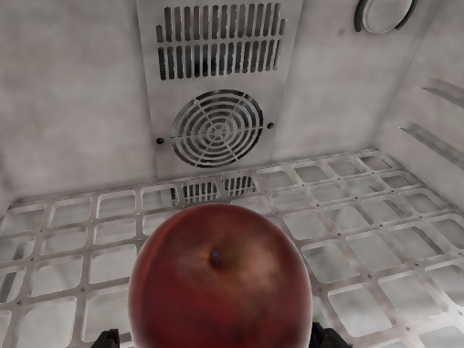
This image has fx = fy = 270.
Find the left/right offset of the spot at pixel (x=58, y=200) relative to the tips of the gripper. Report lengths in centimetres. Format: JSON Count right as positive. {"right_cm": -12.5}
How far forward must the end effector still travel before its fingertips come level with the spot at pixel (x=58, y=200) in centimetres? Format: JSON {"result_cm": 12.8}
